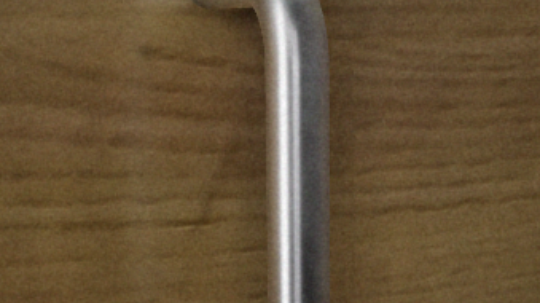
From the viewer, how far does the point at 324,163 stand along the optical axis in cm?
12.7

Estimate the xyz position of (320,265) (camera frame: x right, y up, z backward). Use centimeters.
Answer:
(0.6, -1.4, -12.8)

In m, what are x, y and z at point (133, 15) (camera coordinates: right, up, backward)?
(-0.019, 0.019, -0.147)

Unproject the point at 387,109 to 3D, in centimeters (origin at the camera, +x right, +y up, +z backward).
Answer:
(1.9, 0.7, -16.6)

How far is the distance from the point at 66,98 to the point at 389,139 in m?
0.052

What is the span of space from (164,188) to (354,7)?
41 mm

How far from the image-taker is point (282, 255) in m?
0.127

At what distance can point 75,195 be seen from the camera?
0.146 metres

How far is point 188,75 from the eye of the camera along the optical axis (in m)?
0.151

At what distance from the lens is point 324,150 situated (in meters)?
0.127

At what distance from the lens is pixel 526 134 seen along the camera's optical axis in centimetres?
17.9

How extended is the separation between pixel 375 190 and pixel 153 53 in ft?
0.140

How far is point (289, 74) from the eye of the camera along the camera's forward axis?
12.4cm

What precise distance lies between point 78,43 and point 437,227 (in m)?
0.067

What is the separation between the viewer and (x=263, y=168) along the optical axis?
0.158 meters

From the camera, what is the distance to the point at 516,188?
0.179 meters
